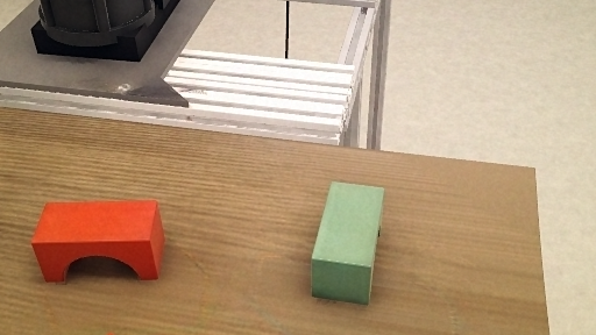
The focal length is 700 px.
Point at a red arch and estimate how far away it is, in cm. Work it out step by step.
Position in the image: (87, 226)
Endpoints: (31, 242), (165, 239)
Apparent size = √((165 - 31)² + (242 - 239)²) = 134 px
Physical size ≈ 6.9 cm
Depth = focal length × physical size / apparent size = 700 × 6.9 / 134 = 36.0 cm
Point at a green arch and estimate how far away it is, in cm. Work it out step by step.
Position in the image: (338, 239)
Endpoints: (337, 301), (355, 185)
Apparent size = √((355 - 337)² + (301 - 185)²) = 117 px
Physical size ≈ 6.5 cm
Depth = focal length × physical size / apparent size = 700 × 6.5 / 117 = 38.9 cm
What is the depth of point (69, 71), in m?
0.540
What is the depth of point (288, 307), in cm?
36.1
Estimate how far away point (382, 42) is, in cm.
93.2
